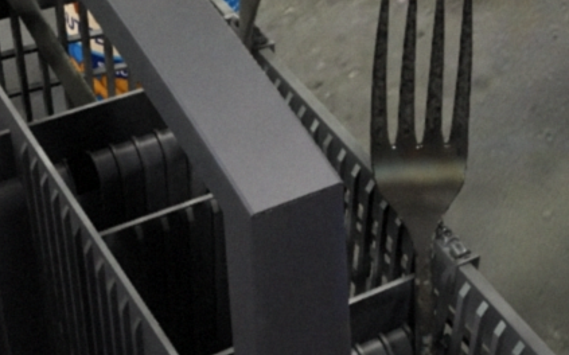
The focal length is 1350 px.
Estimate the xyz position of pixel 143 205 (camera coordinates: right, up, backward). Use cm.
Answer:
(-4.2, -0.8, -40.4)

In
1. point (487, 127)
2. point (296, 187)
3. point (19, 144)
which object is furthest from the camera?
point (487, 127)

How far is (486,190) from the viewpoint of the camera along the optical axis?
20.69 inches

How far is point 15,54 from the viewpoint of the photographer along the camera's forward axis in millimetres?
431

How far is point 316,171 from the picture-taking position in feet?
0.699

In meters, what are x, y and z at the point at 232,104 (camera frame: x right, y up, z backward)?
(-0.009, 0.012, -0.220)

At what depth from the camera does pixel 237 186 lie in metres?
0.210

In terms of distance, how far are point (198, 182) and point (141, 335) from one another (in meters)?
0.101

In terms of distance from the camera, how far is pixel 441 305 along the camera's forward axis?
332mm

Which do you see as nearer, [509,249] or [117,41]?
[117,41]

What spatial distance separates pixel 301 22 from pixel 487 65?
0.285 ft

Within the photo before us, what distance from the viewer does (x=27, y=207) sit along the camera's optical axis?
1.256 ft

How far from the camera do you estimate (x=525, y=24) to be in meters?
0.612

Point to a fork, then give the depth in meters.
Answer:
(401,175), 0.326 meters

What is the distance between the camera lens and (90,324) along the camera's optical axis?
0.359m

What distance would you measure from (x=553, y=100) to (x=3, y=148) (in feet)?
0.900

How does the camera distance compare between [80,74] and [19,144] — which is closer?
[19,144]
